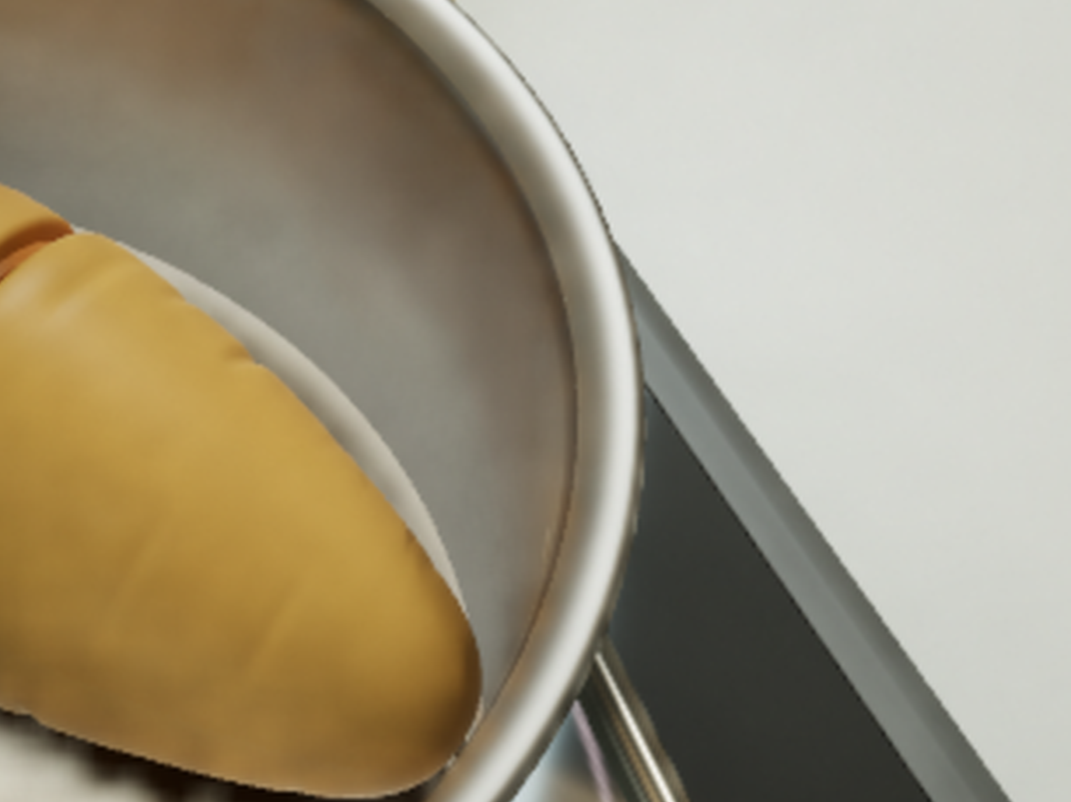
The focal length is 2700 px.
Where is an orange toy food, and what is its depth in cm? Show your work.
Pixel: (222, 621)
Edge pixels: (50, 728), (312, 413)
Size in pixels = √((312 − 50)² + (728 − 413)²) = 410 px
Physical size ≈ 3.1 cm
Depth = focal length × physical size / size in pixels = 2700 × 3.1 / 410 = 20.4 cm
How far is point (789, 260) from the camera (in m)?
0.27
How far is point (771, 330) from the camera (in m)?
0.26
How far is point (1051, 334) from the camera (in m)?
0.26
